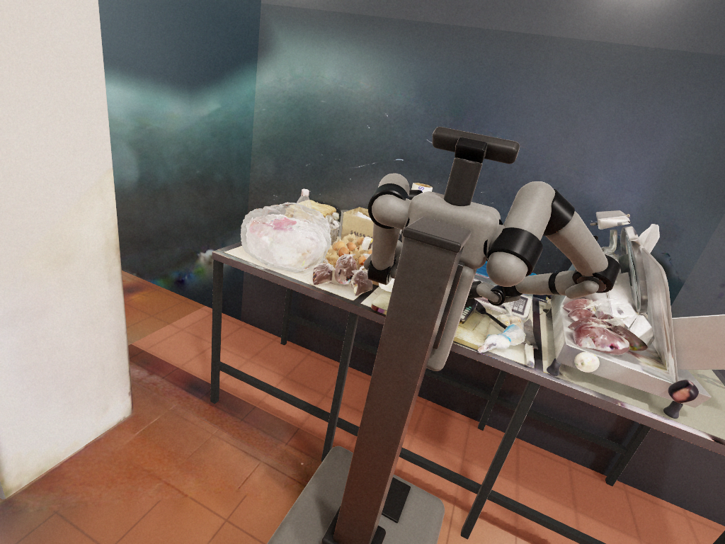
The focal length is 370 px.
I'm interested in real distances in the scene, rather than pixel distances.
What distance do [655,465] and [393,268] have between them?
1.67m

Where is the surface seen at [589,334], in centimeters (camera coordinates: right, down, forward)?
(65.6, 18.1, 106.4)

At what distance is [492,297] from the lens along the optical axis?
3.858 feet

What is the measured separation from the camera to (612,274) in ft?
2.83

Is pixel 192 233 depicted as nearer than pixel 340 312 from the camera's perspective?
No

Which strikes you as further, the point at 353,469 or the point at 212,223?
the point at 212,223

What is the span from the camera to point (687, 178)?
136.1 centimetres

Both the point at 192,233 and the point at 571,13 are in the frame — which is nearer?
the point at 571,13

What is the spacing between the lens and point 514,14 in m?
1.41

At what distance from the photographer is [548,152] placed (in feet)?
4.93

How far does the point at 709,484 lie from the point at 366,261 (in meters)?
1.90

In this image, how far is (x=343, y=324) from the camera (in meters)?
2.15

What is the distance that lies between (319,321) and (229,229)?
0.80 metres

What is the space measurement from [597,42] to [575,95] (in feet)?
0.59

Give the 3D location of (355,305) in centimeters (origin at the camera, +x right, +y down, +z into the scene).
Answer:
(-2.6, 11.8, 128.9)

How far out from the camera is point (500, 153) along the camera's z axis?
2.449ft

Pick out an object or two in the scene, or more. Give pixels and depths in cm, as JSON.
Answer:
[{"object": "meat bag", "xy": [593, 332], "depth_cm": 106.5}, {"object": "large clear bag", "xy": [275, 246], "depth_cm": 138.1}, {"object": "stained cream cutting board", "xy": [463, 336], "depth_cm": 118.9}]

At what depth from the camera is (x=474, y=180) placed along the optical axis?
2.527 ft
